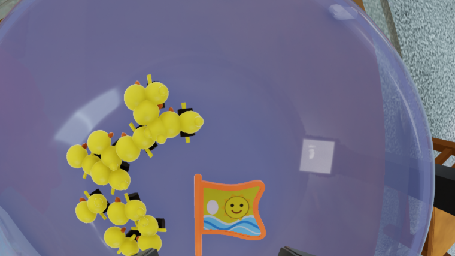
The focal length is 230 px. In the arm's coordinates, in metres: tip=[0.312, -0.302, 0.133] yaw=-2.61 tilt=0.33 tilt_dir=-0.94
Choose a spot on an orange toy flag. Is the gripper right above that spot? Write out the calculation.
Orange toy flag: at (229, 200)
Going straight down, the gripper lands at: (219, 207)
Offset right in the picture ≈ 0.006 m
Offset up in the picture ≈ 0.005 m
Picture right, in the arm's axes = (cos(yaw), sin(yaw)) = (cos(-2.61), sin(-2.61)) = (-0.862, -0.507)
Picture up, in the arm's axes = (-sin(yaw), cos(yaw)) = (0.507, -0.862)
Move = offset right · picture right + offset up · picture up = 0.006 · (-0.862, -0.507) + 0.005 · (0.507, -0.862) = (-0.003, -0.007) m
Goal = tip + move = (0.312, -0.302) + (-0.003, -0.007) = (0.309, -0.309) m
Distance to move = √((-0.003)² + (-0.007)²) = 0.008 m
Lined up (within 0.02 m)? 0.008 < 0.02, so yes
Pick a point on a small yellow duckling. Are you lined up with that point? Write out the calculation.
Small yellow duckling: at (141, 112)
Going straight down, the gripper lands at: (219, 207)
Offset right in the picture ≈ -0.040 m
Offset up in the picture ≈ 0.057 m
Picture right, in the arm's axes = (cos(yaw), sin(yaw)) = (cos(-2.61), sin(-2.61)) = (-0.862, -0.507)
Picture up, in the arm's axes = (-sin(yaw), cos(yaw)) = (0.507, -0.862)
Move = offset right · picture right + offset up · picture up = -0.040 · (-0.862, -0.507) + 0.057 · (0.507, -0.862) = (0.063, -0.029) m
Goal = tip + move = (0.312, -0.302) + (0.063, -0.029) = (0.375, -0.331) m
Distance to move = √(0.063² + (-0.029)²) = 0.069 m
Lined up (within 0.02 m)? 0.069 ≥ 0.02, so no
